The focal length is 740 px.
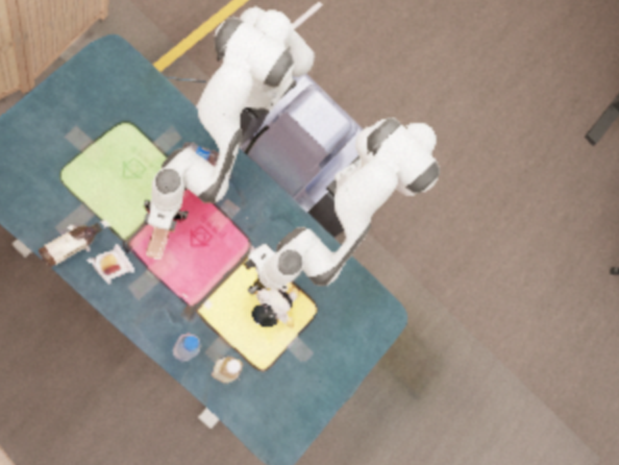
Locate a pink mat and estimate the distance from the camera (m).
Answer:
[179,268], 2.351 m

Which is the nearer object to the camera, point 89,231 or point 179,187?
point 179,187

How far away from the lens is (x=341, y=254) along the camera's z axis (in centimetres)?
203.0

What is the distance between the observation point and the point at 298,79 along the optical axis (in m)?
3.051

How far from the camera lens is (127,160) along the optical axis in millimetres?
2394

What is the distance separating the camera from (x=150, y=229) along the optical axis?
7.732 ft

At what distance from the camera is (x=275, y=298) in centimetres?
235.5

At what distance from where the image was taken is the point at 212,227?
2415mm

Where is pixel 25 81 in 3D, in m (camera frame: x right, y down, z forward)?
(-1.145, -0.610, 3.068)

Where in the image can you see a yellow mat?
(222, 316)

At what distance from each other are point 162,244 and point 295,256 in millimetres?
518

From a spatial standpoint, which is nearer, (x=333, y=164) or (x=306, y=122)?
(x=306, y=122)

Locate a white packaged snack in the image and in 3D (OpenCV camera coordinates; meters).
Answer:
(116, 264), at (-0.586, 0.096, 2.281)

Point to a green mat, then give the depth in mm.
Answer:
(123, 154), 2396 mm

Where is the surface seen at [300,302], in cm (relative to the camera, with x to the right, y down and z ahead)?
(-2.8, 23.0, 243.6)

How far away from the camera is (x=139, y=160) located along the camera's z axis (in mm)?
2405

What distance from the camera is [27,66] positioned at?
2969mm

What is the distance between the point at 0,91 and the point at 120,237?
1.107 m

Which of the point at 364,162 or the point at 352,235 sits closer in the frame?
the point at 352,235

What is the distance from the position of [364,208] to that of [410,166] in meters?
0.160

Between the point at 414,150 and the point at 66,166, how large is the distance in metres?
1.108

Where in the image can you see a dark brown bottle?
(77,241)
